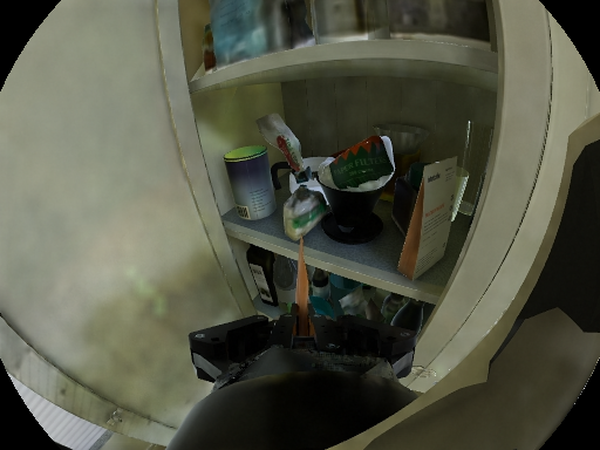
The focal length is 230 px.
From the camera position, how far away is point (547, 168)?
0.10 m

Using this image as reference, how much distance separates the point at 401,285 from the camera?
28.0 cm

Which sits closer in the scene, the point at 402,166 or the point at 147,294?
the point at 147,294

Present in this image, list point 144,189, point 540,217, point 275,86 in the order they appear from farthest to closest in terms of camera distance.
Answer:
point 275,86 → point 144,189 → point 540,217

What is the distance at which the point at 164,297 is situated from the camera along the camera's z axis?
0.28 meters

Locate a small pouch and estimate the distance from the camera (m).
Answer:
[309,210], 0.370 m

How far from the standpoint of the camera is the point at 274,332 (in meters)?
0.11

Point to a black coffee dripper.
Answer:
(348, 213)

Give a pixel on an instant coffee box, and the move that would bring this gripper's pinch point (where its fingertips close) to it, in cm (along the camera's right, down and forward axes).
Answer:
[441, 193], offset (17.2, -11.7, 4.6)

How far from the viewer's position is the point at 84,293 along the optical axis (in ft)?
0.52

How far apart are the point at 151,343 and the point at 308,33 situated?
0.47 m

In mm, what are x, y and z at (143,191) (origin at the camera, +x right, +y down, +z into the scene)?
(-198, -42, 237)

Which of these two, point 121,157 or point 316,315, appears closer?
point 316,315

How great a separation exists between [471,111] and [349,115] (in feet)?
0.95

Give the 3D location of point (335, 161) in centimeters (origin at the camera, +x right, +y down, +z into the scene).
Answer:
(4.8, -8.6, 29.5)

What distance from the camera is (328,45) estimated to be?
16.6 cm

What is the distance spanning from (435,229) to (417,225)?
0.03m

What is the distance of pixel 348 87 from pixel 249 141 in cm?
27.0

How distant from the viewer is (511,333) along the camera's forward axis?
0.031ft

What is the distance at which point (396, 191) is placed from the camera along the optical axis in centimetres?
37.1
